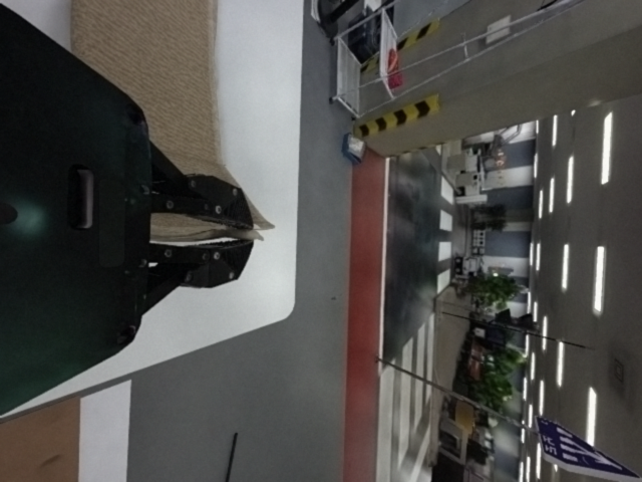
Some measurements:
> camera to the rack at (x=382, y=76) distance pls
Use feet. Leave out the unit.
5
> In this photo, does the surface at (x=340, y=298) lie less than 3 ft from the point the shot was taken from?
No
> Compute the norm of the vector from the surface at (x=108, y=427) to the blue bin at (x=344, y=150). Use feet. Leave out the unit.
8
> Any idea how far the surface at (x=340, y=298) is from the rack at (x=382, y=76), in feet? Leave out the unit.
7
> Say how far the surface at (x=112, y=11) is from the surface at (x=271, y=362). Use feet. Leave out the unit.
5
